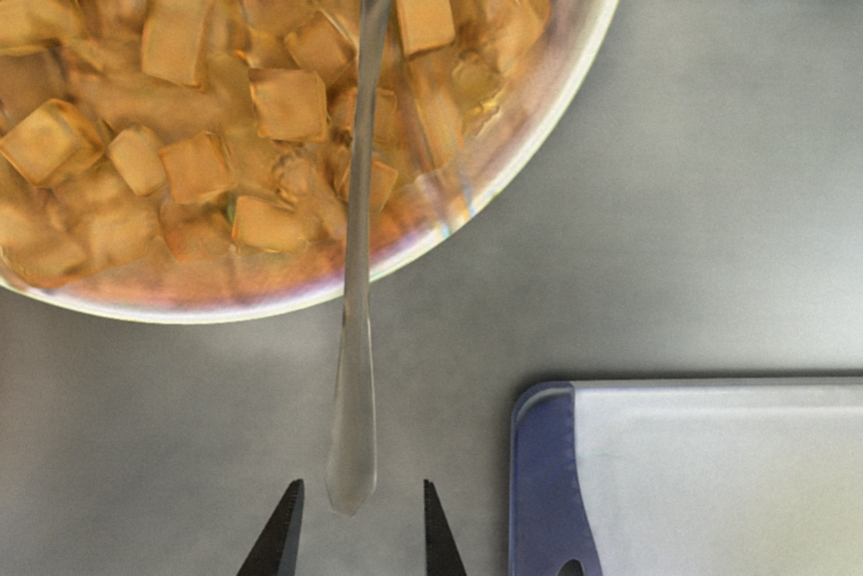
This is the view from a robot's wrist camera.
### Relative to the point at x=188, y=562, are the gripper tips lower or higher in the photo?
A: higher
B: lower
A

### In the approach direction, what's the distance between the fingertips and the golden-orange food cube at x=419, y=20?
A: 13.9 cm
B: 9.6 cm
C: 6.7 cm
B

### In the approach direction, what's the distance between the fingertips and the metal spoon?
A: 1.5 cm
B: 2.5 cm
B

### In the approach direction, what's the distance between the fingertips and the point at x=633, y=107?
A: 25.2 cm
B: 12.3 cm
B

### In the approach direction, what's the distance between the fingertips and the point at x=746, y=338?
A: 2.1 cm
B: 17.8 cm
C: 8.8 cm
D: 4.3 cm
C

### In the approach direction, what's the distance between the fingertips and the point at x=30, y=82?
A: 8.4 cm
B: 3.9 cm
A

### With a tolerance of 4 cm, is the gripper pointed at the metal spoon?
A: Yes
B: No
A

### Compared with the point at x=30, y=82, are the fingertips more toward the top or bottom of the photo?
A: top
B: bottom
B

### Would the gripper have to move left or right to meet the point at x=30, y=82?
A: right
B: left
B

